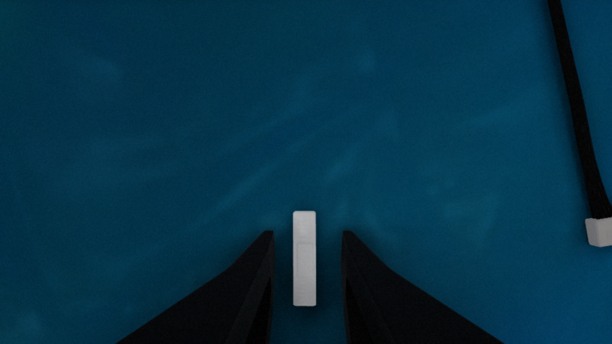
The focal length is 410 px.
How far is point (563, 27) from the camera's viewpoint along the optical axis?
0.424 ft

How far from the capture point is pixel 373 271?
0.303ft

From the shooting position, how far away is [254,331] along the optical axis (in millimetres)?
110

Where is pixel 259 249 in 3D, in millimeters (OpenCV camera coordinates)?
(-12, 20, 108)

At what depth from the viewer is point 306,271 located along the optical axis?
0.127m

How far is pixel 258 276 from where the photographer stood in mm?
94

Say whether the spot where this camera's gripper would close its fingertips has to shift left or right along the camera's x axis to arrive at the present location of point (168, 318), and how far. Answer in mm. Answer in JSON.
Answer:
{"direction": "left", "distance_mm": 24}

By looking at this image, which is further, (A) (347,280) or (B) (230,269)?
(A) (347,280)

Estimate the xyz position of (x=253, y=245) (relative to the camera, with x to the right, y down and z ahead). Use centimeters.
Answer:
(-1.4, 2.0, 11.1)

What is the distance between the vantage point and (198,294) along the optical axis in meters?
0.081

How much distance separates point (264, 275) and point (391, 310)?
0.040 meters

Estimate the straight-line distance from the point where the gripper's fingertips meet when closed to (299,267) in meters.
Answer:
0.007

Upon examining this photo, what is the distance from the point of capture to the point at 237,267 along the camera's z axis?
9.5 centimetres

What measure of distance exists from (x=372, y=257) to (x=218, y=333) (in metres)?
0.047

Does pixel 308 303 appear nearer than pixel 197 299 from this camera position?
No

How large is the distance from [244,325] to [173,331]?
0.017 m

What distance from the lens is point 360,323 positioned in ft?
0.366

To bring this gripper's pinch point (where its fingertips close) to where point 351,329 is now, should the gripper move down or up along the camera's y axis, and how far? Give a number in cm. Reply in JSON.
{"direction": "down", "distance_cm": 1.9}

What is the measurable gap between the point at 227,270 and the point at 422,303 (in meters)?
0.043

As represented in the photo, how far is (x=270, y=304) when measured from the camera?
0.117m

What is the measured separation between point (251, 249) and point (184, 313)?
0.036m

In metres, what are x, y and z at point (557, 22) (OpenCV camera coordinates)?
(0.079, -0.047, 0.129)

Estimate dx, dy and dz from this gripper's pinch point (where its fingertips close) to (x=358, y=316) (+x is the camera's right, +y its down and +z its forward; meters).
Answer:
(0.014, 0.016, -0.018)

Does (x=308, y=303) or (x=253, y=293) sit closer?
(x=253, y=293)

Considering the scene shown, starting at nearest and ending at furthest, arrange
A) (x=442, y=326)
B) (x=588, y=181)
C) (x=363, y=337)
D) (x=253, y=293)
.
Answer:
(x=442, y=326) → (x=253, y=293) → (x=363, y=337) → (x=588, y=181)

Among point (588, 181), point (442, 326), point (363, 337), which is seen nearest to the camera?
point (442, 326)
